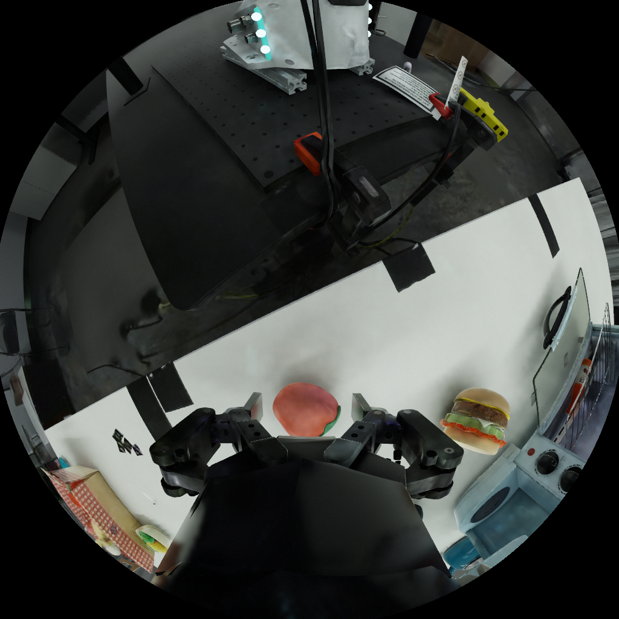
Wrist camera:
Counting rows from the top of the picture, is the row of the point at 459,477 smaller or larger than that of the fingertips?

Larger.

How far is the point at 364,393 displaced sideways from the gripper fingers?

Right 6cm.

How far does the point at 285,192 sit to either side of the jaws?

Left 2cm.

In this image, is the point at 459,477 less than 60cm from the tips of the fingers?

Yes.

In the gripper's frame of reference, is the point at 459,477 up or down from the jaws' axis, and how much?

Down 17cm.

